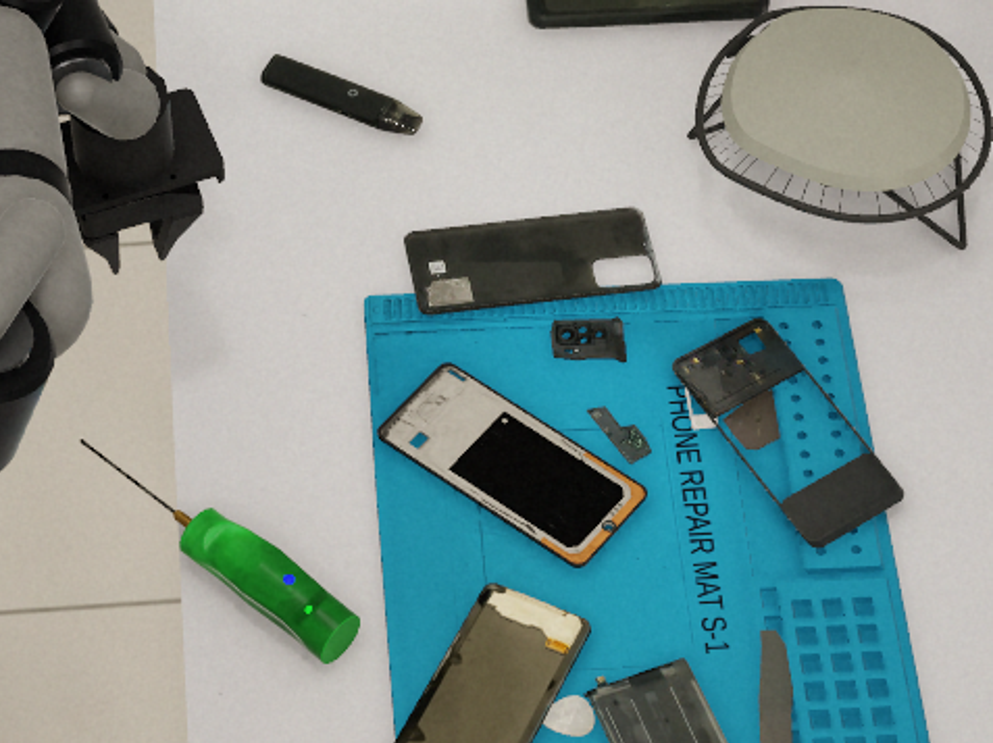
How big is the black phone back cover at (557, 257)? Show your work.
Physical size ≈ 15.4 cm
Edges: (410, 274), (651, 247)
Size in the image = √((651 − 410)² + (274 − 247)²) = 243 px
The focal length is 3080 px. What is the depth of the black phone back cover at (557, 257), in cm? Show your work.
Distance from the camera = focal length × physical size ÷ size in the image = 3080 × 15.4 ÷ 243 = 195.2 cm
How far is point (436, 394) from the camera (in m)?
1.88
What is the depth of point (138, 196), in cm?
173.9
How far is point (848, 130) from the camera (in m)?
1.87
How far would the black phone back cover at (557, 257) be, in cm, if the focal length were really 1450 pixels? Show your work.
Distance from the camera = focal length × physical size ÷ size in the image = 1450 × 15.4 ÷ 243 = 91.9 cm
